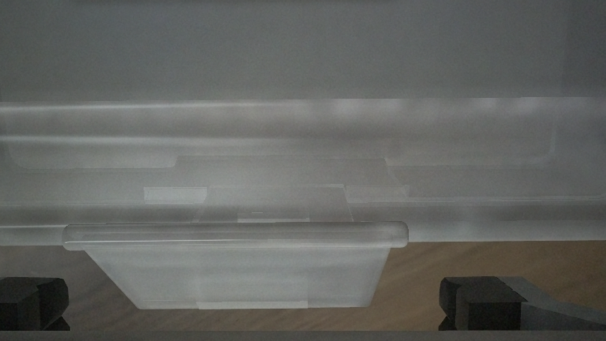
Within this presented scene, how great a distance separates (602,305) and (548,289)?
3.2 cm

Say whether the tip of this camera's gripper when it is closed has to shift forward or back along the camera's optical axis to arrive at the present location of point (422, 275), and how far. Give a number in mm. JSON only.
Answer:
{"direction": "forward", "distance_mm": 172}

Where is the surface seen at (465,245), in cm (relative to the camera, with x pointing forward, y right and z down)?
(27.0, 8.5, 3.9)

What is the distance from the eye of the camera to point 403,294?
0.276 metres

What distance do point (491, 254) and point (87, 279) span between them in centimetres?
21.3

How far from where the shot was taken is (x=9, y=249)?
269mm

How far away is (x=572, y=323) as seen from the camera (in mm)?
74

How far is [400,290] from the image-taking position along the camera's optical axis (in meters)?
0.275

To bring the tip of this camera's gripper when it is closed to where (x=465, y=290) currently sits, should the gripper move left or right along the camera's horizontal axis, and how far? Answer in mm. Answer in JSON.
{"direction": "right", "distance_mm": 37}

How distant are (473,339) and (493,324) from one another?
0.041 metres

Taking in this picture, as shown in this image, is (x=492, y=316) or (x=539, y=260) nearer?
(x=492, y=316)

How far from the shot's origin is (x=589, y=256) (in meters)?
0.272

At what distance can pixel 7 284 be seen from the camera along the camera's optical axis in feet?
0.297

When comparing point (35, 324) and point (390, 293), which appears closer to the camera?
point (35, 324)

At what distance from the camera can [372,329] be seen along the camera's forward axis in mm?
280

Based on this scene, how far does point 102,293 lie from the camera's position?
10.81 inches

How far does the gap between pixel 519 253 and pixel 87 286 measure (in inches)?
9.01

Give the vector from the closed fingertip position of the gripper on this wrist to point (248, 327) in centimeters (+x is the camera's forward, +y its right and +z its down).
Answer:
(17.9, -2.0, 5.7)

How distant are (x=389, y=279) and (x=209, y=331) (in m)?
0.236

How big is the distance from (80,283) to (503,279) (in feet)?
0.788

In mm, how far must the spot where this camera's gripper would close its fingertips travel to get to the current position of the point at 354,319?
189

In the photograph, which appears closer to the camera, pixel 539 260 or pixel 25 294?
pixel 25 294

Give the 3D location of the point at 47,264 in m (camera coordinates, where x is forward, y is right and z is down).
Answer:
(0.271, -0.134, 0.049)

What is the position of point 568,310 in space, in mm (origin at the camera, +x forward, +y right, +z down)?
(77, 39, 21)

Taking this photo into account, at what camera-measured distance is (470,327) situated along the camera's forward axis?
8.2 centimetres
